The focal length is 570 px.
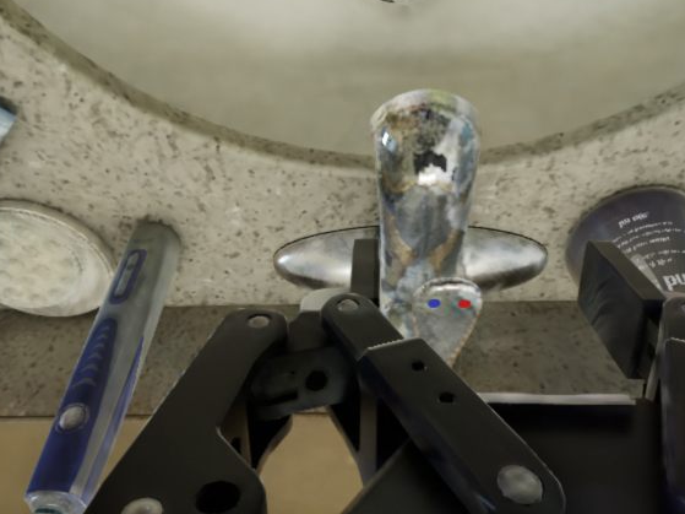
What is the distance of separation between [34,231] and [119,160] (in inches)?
2.84

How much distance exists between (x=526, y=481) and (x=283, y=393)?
61 mm

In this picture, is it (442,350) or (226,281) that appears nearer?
(442,350)

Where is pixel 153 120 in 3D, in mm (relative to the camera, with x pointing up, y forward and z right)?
(68, 284, -94)

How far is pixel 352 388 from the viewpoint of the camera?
0.418 ft

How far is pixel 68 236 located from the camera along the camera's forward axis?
12.94 inches

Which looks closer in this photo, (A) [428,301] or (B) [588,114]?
(A) [428,301]

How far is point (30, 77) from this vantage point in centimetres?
27.0

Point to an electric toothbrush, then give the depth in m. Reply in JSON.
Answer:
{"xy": [153, 265], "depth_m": 0.309}

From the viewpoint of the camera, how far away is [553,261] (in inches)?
13.55

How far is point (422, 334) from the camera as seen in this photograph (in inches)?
8.05

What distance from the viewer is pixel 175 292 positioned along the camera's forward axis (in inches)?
14.71

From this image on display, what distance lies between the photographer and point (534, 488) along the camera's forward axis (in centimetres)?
7.4

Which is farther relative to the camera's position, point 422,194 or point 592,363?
point 592,363

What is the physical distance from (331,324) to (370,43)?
0.316 meters

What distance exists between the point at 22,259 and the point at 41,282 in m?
0.019

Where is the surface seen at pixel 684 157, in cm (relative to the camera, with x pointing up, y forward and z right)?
(5.1, 28.8, 17.8)

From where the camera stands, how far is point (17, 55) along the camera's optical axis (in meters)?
0.262
